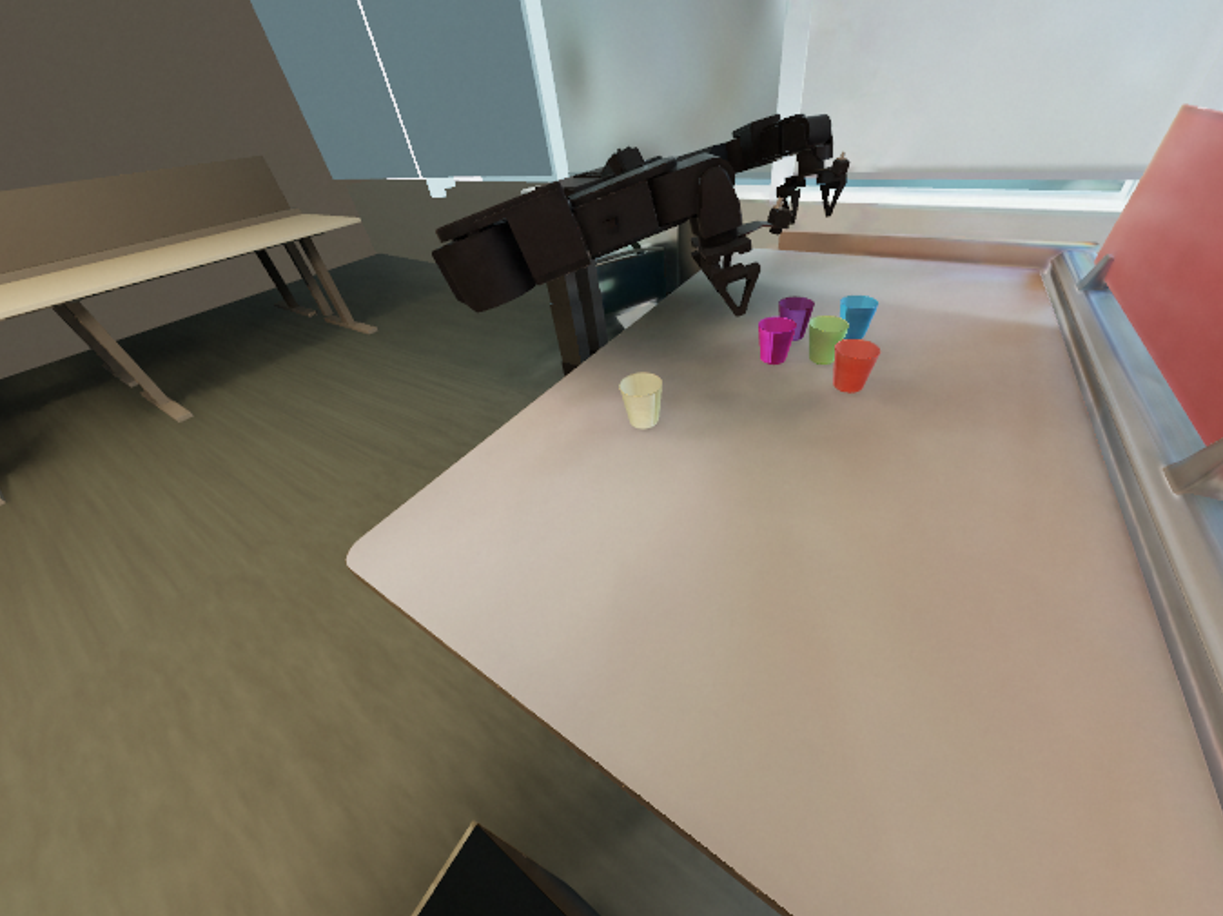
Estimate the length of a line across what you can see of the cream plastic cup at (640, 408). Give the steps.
True span ≈ 9.9 cm
Edge pixels: (640, 373), (640, 427)
Span in pixels = 427 − 373 = 54 px
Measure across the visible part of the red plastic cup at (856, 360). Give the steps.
True span ≈ 10.3 cm
Edge pixels: (853, 393), (858, 339)
Span in pixels = √((858 − 853)² + (393 − 339)²) = 54 px
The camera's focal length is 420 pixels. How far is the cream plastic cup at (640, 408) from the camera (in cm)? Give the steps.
Depth = focal length × true span / span in pixels = 420 × 9.9 / 54 = 77.0 cm
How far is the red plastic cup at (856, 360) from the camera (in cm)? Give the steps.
Depth = focal length × true span / span in pixels = 420 × 10.3 / 54 = 80.1 cm
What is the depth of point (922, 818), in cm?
34.1
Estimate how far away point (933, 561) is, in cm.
51.6
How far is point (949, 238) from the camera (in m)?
1.253
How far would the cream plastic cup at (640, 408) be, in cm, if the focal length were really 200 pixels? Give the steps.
Depth = focal length × true span / span in pixels = 200 × 9.9 / 54 = 36.7 cm
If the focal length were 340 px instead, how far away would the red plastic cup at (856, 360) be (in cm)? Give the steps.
Depth = focal length × true span / span in pixels = 340 × 10.3 / 54 = 64.9 cm
